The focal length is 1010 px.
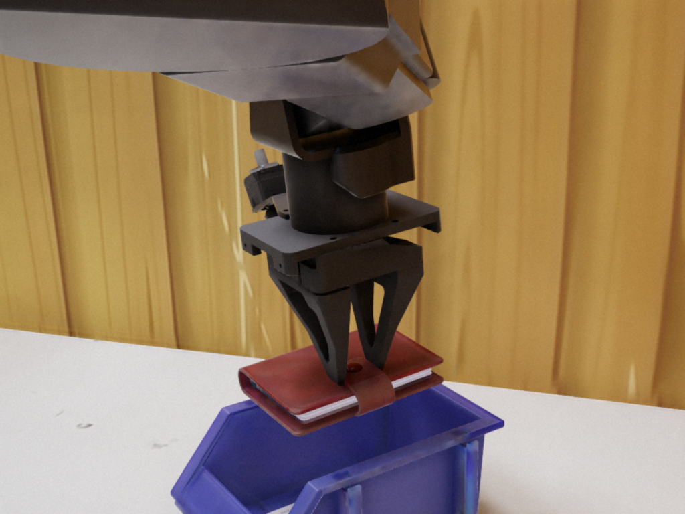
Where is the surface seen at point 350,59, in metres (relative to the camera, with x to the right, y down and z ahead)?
(0.002, -0.060, 0.304)

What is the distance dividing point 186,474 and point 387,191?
225 millimetres

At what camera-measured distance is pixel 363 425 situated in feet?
2.36

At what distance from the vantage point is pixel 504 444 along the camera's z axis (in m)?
0.76

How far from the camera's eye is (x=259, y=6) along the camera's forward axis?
230mm

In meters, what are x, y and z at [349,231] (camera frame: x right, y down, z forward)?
(0.004, -0.014, 0.556)

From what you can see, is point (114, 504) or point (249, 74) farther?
point (114, 504)

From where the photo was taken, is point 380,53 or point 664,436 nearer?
point 380,53

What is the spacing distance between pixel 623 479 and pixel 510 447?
87 mm

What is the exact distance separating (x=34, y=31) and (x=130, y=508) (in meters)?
0.52

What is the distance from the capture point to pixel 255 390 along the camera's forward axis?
64.3 cm

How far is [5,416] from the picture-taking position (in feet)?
2.71

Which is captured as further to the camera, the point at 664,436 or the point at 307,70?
the point at 664,436

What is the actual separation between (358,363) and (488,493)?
155 millimetres

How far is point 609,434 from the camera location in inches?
30.29

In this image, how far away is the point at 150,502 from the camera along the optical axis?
0.70m

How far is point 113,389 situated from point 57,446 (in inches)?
3.88

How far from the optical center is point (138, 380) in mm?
882

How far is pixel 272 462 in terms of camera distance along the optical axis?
0.68 m

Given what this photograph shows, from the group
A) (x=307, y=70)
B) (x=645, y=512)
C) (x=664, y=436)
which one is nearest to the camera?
(x=307, y=70)

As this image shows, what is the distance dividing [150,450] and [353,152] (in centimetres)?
34.2

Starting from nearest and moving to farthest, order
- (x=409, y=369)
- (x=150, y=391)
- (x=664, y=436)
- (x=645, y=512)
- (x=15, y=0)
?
(x=15, y=0) → (x=409, y=369) → (x=645, y=512) → (x=664, y=436) → (x=150, y=391)

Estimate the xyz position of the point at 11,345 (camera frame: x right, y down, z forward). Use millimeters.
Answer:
(-316, 85, 961)
